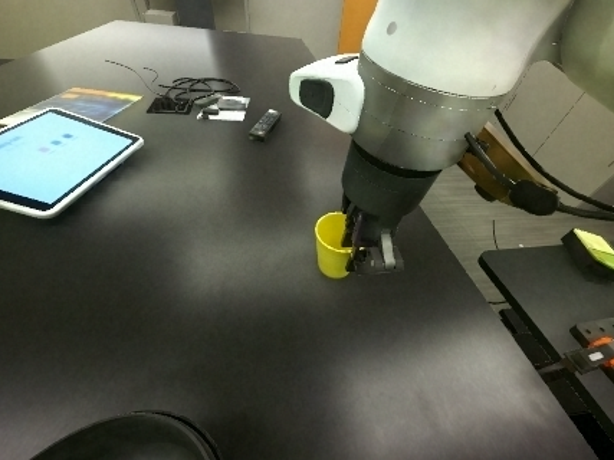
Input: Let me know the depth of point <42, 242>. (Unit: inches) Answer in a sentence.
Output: I'd say 16 inches.
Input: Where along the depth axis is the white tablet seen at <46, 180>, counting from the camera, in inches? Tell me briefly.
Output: Close to 17 inches.
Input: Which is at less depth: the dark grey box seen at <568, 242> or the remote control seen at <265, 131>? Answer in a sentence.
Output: Pretty sure it's the dark grey box.
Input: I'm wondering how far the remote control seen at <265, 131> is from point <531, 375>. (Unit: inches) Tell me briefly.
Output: Approximately 29 inches.
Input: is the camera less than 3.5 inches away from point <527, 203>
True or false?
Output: False.
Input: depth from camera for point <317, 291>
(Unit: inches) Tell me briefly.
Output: About 14 inches.
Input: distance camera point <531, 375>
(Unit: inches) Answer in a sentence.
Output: It's about 11 inches away.
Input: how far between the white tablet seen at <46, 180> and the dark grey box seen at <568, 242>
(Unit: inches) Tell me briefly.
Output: Looks like 37 inches.
